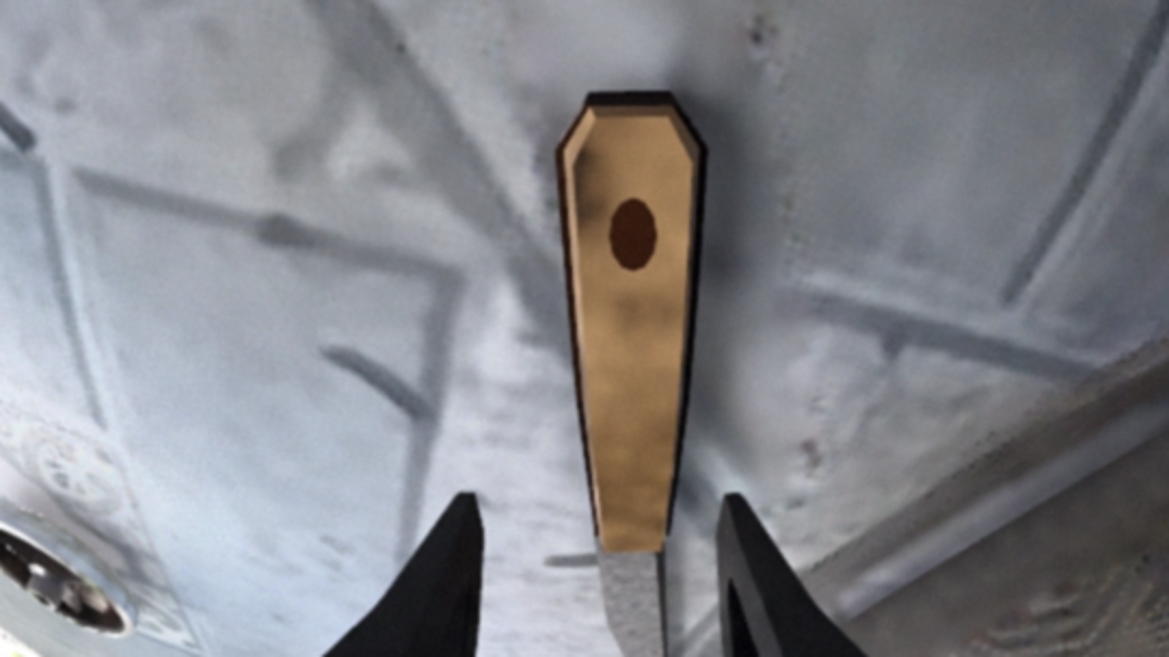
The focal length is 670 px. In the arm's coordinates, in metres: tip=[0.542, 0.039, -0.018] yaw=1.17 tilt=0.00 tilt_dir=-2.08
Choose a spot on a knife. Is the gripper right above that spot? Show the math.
Knife: at (632, 316)
Going straight down, the gripper lands at: (600, 476)
Error right in the image ~ 0.005 m
Error up in the image ~ 0.039 m
Image right, in the arm's axes = (cos(yaw), sin(yaw)) = (cos(1.17), sin(1.17)) = (0.390, 0.921)
Image up, in the arm's axes = (-sin(yaw), cos(yaw)) = (-0.921, 0.390)
Move = error right * image right + error up * image up = 0.005 * (0.390, 0.921) + 0.039 * (-0.921, 0.390) = (-0.034, 0.020) m
Target = tip + move = (0.542, 0.039) + (-0.034, 0.020) = (0.508, 0.059) m
Distance to move = sqrt((-0.034)**2 + 0.020**2) = 0.039 m
Lined up (within 0.02 m)? 0.039 >= 0.02, so no
